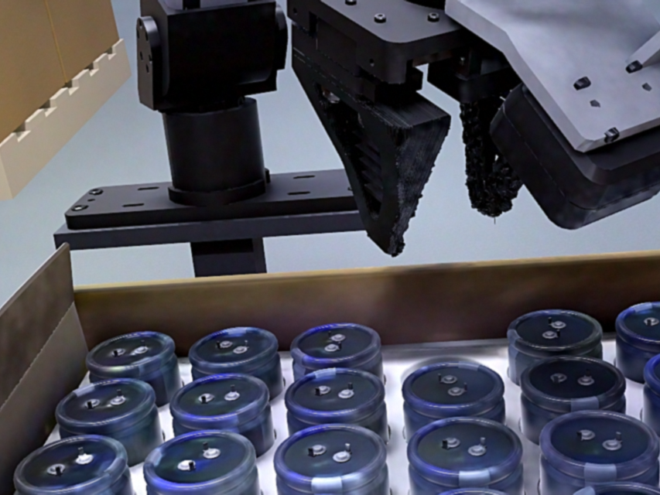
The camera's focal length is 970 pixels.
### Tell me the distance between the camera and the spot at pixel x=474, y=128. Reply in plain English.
It's 0.38m away.

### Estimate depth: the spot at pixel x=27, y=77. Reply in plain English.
About 2.14m from the camera.

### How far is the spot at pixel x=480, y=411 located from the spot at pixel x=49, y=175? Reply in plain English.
I'd say 1.89m.

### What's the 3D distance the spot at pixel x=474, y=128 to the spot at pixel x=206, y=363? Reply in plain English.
Approximately 0.14m.

